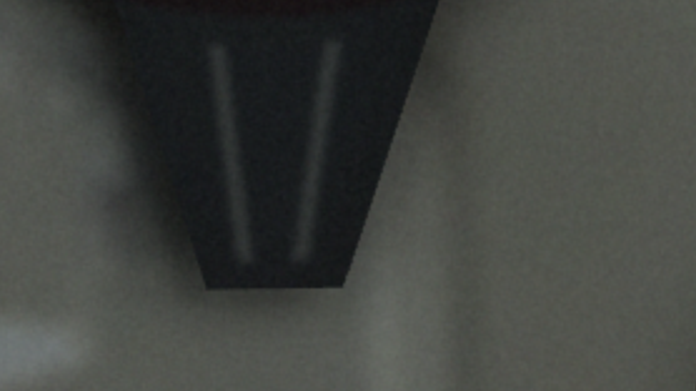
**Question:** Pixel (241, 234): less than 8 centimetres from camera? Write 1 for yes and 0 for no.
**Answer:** 0

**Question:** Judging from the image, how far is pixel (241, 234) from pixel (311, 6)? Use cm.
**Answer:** ~1.4 centimetres

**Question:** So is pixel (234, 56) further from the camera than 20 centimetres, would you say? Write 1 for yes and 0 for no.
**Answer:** 0

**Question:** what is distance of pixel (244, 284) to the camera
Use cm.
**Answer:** ~10.3 centimetres

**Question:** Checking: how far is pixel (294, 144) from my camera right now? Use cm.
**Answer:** ~10.0 centimetres

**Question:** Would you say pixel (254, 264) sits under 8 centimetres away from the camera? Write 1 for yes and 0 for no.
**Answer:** 0

